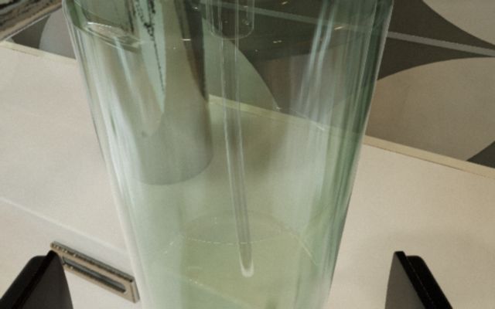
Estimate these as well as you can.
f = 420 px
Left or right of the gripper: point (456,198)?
Right.

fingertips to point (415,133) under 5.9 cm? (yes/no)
No.

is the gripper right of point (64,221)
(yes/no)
Yes.

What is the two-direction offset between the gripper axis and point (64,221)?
Left by 7.8 cm, then down by 3.0 cm.

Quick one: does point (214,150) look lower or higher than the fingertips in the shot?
Higher.

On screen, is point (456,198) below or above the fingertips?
Above.

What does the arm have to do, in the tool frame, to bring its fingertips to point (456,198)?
Right by 10.8 cm, then down by 2.7 cm, then forward by 8.0 cm.

